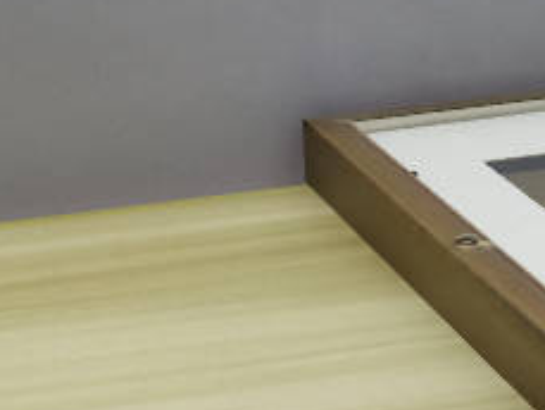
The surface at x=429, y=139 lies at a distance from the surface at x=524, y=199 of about 3.1 in.
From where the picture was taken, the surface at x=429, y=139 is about 32.3 in away.
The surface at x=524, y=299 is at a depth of 25.4 in.
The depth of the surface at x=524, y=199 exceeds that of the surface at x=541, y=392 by 4.8 in.
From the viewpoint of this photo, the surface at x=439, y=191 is 29.9 in away.
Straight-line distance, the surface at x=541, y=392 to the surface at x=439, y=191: 5.8 in.
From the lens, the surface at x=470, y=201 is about 29.5 in away.
